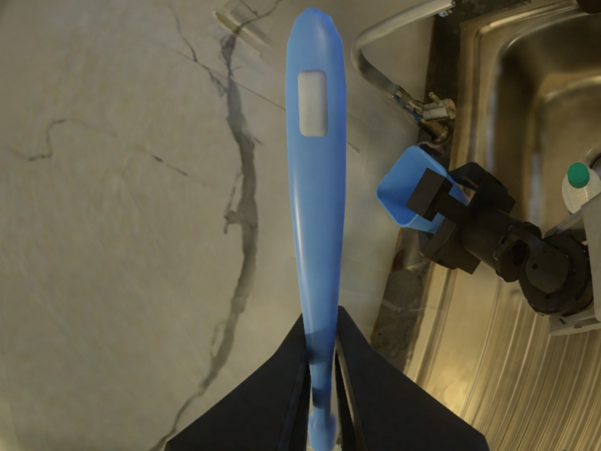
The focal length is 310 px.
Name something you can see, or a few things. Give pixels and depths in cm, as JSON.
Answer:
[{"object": "cleaning brush", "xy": [325, 182], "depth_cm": 6.2}, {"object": "steel tap handle", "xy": [436, 108], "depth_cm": 38.6}, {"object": "steel sink tap spout", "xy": [370, 71], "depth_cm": 36.2}]

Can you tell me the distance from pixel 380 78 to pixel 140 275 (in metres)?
0.370

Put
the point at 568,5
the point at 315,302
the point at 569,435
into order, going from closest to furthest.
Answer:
1. the point at 315,302
2. the point at 569,435
3. the point at 568,5

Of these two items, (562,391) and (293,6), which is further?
(293,6)

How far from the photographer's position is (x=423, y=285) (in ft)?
1.351

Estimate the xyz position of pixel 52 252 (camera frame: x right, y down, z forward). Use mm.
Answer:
(-232, 30, 230)

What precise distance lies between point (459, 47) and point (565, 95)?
0.241 meters

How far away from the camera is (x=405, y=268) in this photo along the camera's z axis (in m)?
0.447

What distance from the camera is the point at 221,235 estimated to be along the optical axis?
32.4cm

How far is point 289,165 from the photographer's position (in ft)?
0.210

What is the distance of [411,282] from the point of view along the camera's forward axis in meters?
0.431

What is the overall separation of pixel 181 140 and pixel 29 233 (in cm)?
18.1

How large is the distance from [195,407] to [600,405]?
0.444 m

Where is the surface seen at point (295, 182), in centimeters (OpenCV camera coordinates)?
(-0.1, -0.9, 6.4)

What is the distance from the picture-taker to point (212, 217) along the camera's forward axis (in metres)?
0.317

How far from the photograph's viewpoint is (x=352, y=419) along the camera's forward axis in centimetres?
5.7

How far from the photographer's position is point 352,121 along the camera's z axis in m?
0.413

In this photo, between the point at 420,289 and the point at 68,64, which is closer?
the point at 68,64
